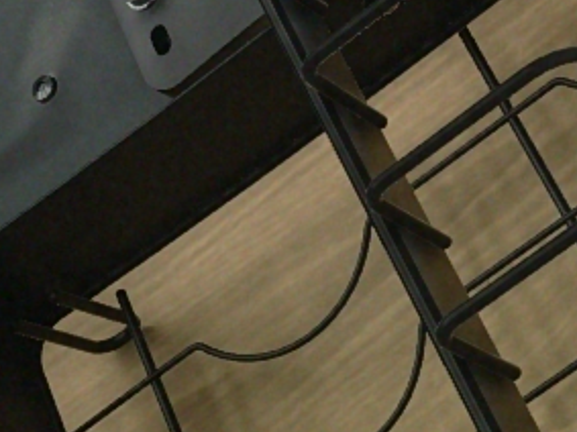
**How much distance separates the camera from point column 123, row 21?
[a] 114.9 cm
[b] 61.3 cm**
b

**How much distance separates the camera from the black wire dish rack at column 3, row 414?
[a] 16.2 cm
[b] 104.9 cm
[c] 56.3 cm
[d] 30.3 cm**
c

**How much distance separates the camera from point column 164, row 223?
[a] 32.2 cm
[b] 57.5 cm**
b

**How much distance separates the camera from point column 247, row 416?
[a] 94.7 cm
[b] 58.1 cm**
b

